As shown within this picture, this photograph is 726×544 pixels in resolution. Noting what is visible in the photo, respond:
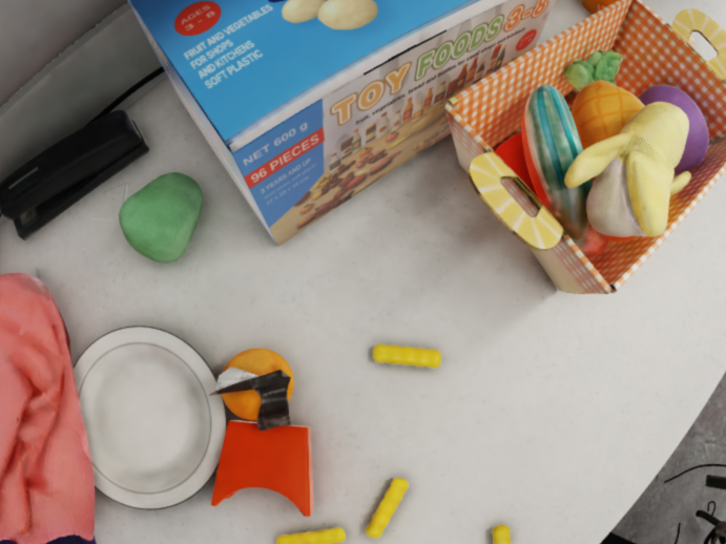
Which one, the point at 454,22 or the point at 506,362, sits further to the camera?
the point at 506,362

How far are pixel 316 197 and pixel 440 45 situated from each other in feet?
0.50

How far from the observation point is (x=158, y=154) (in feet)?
1.43

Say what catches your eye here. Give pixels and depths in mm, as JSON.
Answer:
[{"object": "blue toy food box", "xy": [258, 46], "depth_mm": 261}, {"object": "yellow peeled banana toy", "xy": [619, 162], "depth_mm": 290}]

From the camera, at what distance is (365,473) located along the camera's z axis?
0.36 metres

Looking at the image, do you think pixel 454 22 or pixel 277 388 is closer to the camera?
pixel 454 22

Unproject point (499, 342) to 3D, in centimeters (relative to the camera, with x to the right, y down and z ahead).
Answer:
(11.3, 5.9, 38.8)

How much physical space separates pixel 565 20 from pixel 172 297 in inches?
20.51

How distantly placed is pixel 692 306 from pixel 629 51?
0.26 meters

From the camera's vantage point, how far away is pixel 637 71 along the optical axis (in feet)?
1.37

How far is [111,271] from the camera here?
1.326 ft

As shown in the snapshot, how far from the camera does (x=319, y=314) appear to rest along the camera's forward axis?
39.5 centimetres

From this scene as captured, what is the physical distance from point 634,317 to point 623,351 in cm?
3.3

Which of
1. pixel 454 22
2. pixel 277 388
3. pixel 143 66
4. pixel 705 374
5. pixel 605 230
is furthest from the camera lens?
pixel 143 66

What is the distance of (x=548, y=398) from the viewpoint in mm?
375

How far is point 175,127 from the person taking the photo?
17.43 inches

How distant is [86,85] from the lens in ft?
1.29

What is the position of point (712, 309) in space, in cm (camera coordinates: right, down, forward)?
(34.6, 3.9, 39.3)
